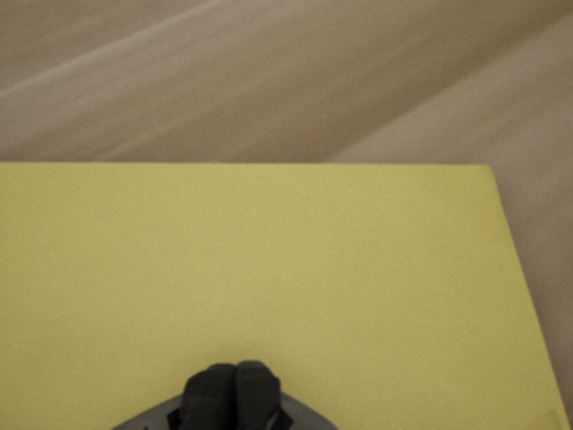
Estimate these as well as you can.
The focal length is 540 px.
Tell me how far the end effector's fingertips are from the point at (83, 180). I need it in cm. I'd put it at 8.7 centimeters.
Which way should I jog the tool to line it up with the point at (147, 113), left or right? Should be left.
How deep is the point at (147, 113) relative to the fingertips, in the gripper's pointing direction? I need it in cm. About 9.0 centimeters, forward only.
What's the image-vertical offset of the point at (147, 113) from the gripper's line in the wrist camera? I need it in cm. 4.5 centimeters up in the wrist view.
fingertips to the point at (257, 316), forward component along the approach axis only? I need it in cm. About 3.0 centimeters along the axis.
